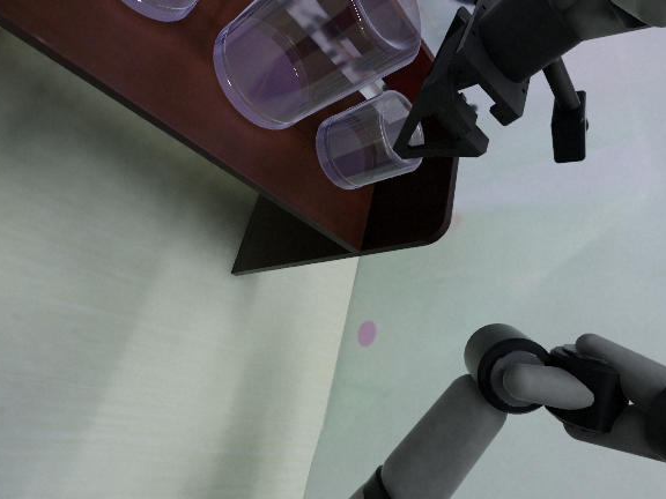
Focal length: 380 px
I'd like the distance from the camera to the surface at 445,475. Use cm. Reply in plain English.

The surface at 445,475 has a depth from the camera of 30.8 centimeters.

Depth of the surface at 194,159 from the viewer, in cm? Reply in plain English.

The surface at 194,159 has a depth from the camera of 60.0 centimeters.

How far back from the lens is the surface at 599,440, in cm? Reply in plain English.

The camera's distance to the surface at 599,440 comes out to 27.5 centimeters.

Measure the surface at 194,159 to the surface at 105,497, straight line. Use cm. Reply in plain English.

The real-world distance between the surface at 194,159 and the surface at 105,497 is approximately 46.0 centimeters.

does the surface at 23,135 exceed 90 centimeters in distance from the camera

no

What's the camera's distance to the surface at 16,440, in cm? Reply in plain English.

The range from the camera to the surface at 16,440 is 42.3 centimeters.

